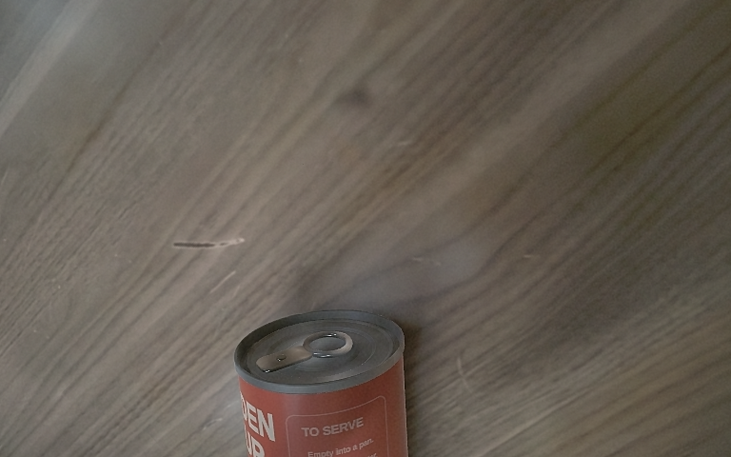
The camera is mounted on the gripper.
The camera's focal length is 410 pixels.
Q: What's the depth of the surface at (605, 98) in this frame? Roughly is fine.
A: ~16 centimeters
Q: What's the camera depth reading for the surface at (161, 41)? Roughly is fine.
A: ~19 centimeters
Q: Is the surface at (534, 201) nearer than 7.7 centimeters to the camera or not? Answer yes or no.
A: no
Q: Distance from the surface at (665, 347) to the surface at (161, 41)? Roughly is fine.
A: ~26 centimeters
Q: Find the distance between the surface at (699, 328) and the camera. Roughly is fine.
A: ~17 centimeters
